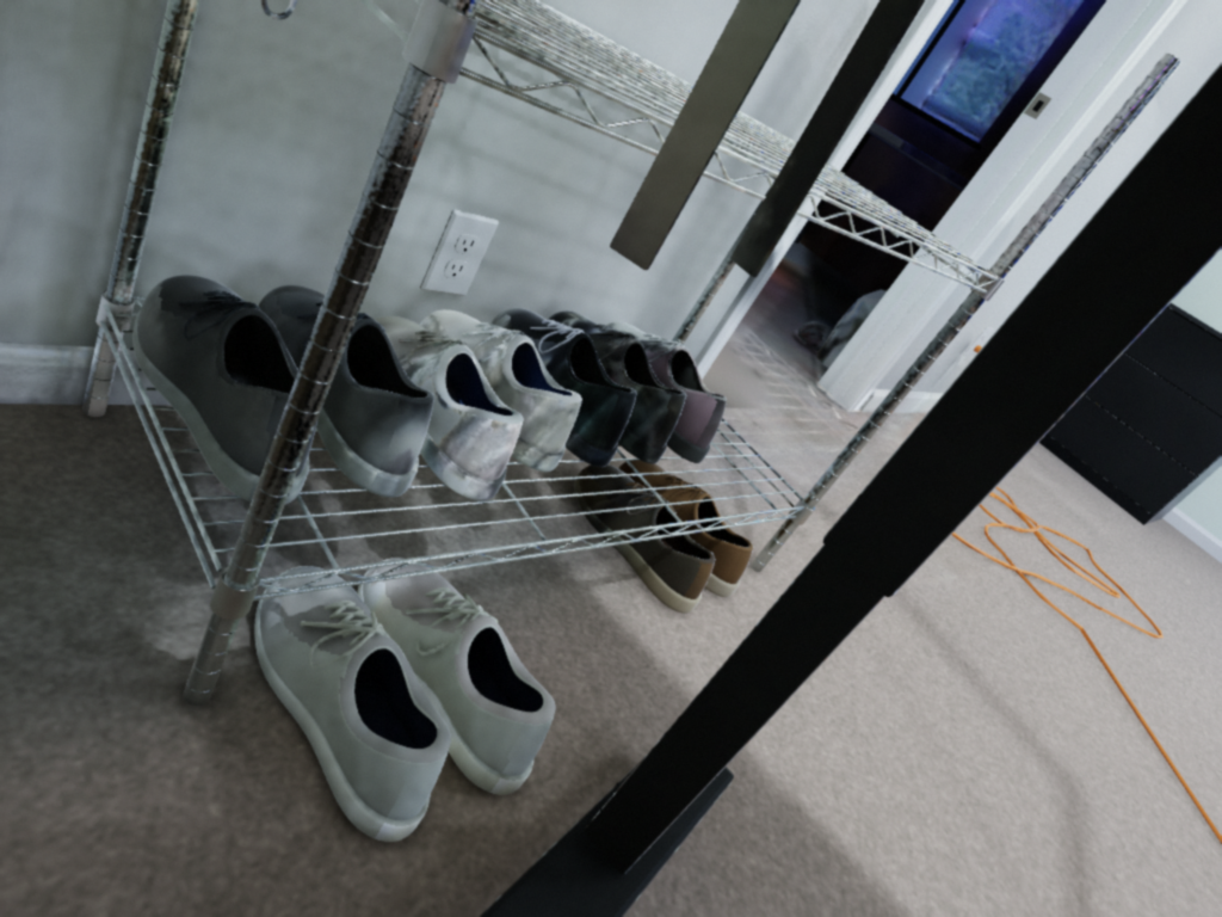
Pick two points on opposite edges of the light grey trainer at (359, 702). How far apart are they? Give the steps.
Real span ~ 10.6 cm
Edge pixels: (305, 734), (413, 672)
Span in pixels = sqrt((413 - 305)**2 + (734 - 672)**2) = 125 px
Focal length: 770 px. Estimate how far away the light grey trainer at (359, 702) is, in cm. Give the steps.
Depth = focal length * real span / span in pixels = 770 * 10.6 / 125 = 65.3 cm
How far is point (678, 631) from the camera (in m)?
1.072
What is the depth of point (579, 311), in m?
1.276
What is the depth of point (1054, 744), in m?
1.354
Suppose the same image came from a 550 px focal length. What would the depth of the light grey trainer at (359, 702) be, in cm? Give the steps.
Depth = focal length * real span / span in pixels = 550 * 10.6 / 125 = 46.6 cm
